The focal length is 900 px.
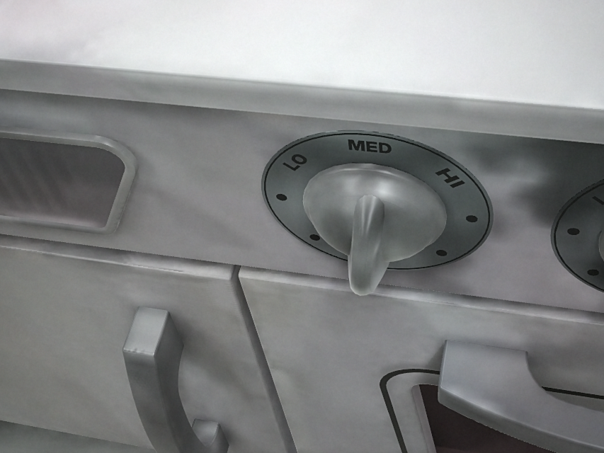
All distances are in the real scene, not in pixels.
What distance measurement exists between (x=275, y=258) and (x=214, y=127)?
59 millimetres

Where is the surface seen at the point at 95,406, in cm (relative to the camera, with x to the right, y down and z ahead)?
(-9.4, 8.2, 40.7)

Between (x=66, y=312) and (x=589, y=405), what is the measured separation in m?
0.185

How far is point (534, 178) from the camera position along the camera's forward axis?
210mm

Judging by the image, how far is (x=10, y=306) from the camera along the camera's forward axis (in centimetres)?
33.5

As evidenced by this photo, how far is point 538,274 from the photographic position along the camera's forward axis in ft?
0.797

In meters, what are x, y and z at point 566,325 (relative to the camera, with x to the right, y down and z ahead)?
(0.076, 0.028, 0.259)

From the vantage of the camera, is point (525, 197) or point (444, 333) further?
point (444, 333)

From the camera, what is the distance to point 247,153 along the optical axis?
226mm

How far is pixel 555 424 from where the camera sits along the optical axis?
0.860 ft

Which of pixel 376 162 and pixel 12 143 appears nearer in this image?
pixel 376 162

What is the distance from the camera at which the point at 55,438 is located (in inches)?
21.99

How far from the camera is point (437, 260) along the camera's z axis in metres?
0.247

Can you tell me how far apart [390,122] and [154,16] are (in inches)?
2.42

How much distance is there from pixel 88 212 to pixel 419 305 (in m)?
0.101

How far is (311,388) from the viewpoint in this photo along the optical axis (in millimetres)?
337

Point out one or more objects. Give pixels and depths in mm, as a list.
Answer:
- toy oven knob [400,211]: 218 mm

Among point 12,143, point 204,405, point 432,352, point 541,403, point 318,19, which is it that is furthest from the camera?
point 204,405
